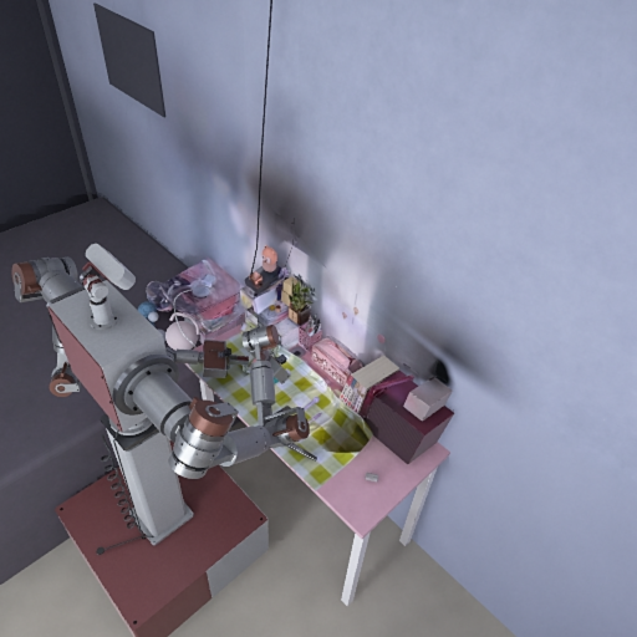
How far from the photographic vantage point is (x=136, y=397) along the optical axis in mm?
1332

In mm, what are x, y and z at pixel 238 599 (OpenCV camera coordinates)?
(-319, 1114, 2196)

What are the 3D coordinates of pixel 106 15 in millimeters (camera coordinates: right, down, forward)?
(-868, -1240, 2264)

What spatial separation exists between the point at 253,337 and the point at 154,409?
519 mm

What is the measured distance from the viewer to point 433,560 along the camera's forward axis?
2349 mm

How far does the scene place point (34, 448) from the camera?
1.995 metres

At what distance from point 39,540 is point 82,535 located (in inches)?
11.75

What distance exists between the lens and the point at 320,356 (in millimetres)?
2120

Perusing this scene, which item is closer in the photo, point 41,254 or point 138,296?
point 138,296

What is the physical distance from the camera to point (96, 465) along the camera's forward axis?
7.185 feet

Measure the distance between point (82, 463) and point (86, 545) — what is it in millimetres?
299

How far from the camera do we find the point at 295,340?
2.233 m

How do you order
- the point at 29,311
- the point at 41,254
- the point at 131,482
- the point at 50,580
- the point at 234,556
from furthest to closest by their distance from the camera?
the point at 41,254, the point at 29,311, the point at 50,580, the point at 234,556, the point at 131,482

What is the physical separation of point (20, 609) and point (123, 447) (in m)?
1.067

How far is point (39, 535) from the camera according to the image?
85.47 inches

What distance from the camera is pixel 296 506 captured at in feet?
8.180

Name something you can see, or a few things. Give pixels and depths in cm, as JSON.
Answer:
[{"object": "pink pencil case", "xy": [332, 361], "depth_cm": 208.3}, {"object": "grey box", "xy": [431, 393], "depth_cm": 173.9}, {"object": "dark maroon box", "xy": [390, 424], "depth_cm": 184.0}]

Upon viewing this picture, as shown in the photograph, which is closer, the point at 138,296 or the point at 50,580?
the point at 50,580
